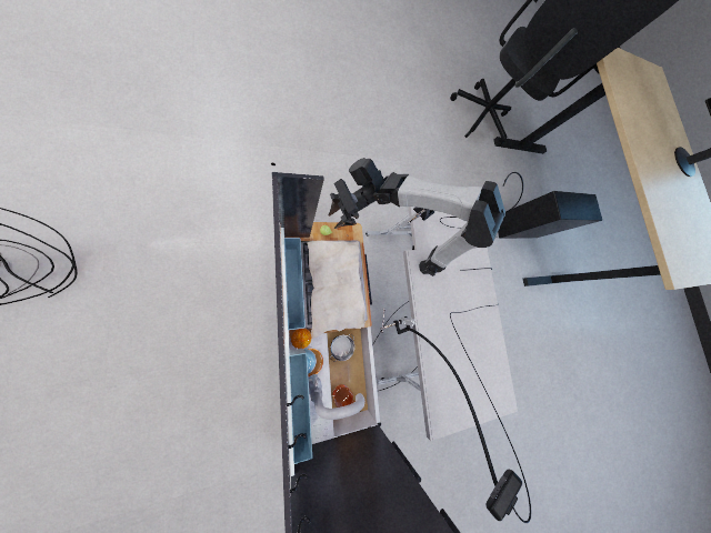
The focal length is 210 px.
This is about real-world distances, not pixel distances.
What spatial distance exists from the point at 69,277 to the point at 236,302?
699 mm

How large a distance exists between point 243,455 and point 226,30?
2.52 meters

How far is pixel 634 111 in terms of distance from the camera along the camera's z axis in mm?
1222

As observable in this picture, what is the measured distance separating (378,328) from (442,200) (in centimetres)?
100.2

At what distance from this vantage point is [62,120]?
1037 millimetres

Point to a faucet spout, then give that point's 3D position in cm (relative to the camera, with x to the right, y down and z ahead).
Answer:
(329, 414), at (-6.3, 35.7, 50.1)

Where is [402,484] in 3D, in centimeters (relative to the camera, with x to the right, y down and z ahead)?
(11.0, 50.9, 48.5)

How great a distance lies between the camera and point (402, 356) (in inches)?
52.62

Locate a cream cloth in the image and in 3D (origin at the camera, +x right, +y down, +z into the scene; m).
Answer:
(330, 290), at (-0.085, 0.081, 0.704)

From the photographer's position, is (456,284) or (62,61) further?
(62,61)

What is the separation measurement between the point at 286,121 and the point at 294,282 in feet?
4.15

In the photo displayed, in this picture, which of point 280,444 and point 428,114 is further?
point 428,114

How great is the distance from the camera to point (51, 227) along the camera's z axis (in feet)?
3.15

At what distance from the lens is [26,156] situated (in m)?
0.98

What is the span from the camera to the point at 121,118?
111.1 cm

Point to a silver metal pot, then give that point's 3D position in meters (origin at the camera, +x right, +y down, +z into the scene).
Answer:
(342,343), at (-0.051, 0.306, 0.823)

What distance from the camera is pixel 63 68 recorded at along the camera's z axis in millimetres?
1075

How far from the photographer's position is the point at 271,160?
1.30 m

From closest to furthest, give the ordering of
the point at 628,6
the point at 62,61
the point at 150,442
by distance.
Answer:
the point at 150,442
the point at 628,6
the point at 62,61

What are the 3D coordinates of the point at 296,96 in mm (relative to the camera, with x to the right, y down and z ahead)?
(-408, -1171, 1428)
